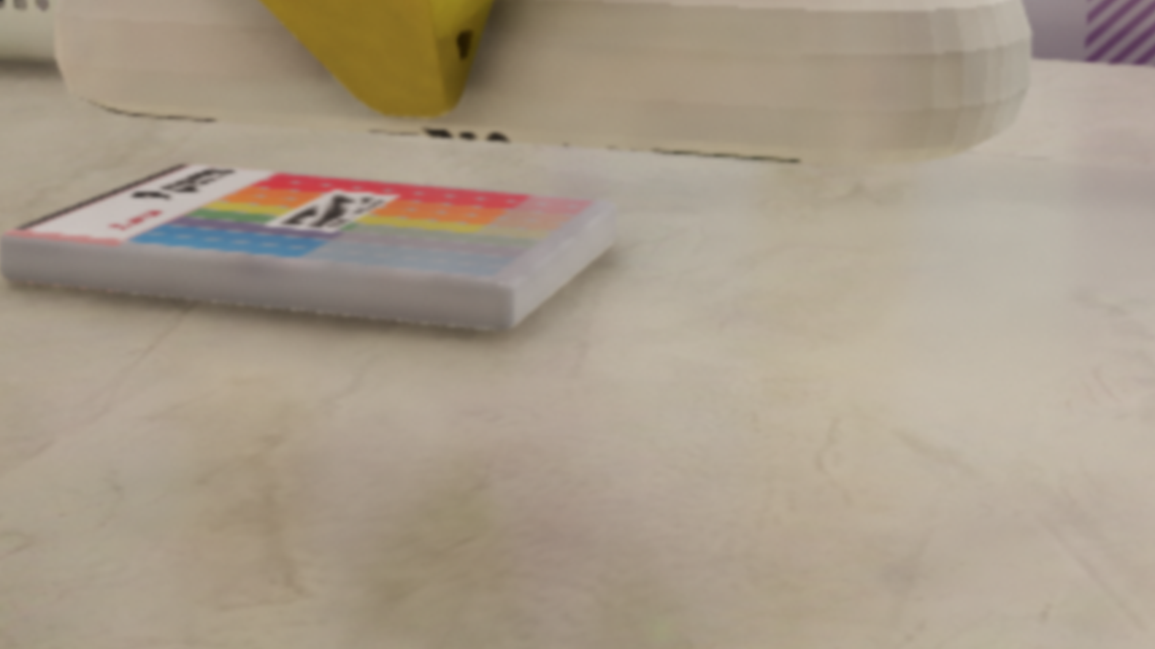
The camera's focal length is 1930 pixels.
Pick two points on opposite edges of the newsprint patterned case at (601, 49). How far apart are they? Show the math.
Physical span ≈ 15.9 cm
Edge pixels: (54, 34), (1030, 62)
Apparent span = sqrt((1030 - 54)^2 + (62 - 34)^2) = 976 px
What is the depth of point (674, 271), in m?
0.53
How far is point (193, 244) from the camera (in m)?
0.49
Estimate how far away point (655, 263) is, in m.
0.54
